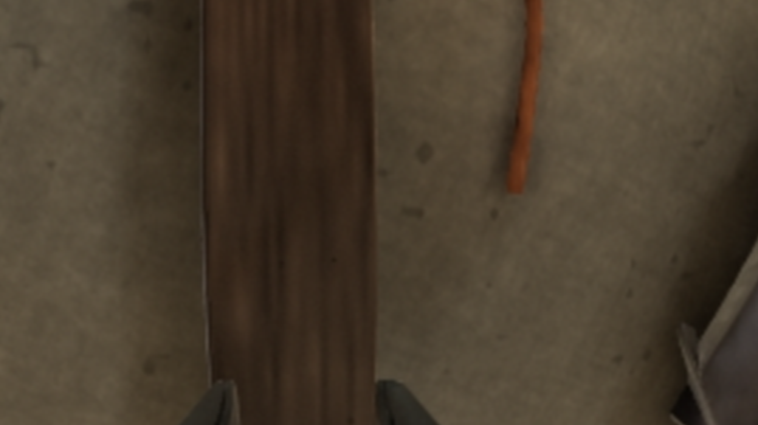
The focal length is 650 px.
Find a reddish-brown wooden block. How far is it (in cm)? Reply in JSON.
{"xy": [260, 7], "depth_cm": 14.4}
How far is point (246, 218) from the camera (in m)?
0.14
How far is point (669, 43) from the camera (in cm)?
20.0
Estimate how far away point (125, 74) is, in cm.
18.9
